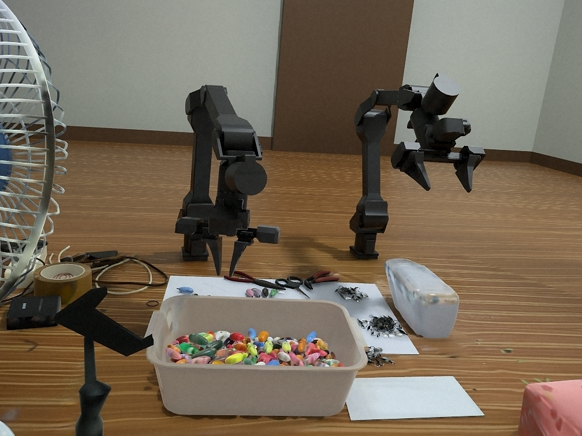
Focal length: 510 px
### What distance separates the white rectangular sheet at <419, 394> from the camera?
About 798 mm.

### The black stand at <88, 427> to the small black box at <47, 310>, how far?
About 546 mm.

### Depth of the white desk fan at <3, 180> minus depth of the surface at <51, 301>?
About -387 mm.

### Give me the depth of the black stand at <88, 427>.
About 435 mm.

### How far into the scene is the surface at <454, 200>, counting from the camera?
About 2196 mm.

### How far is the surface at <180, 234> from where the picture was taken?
About 1452 mm.

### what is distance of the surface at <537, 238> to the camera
About 1737 mm.

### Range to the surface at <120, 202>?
About 1714 mm.

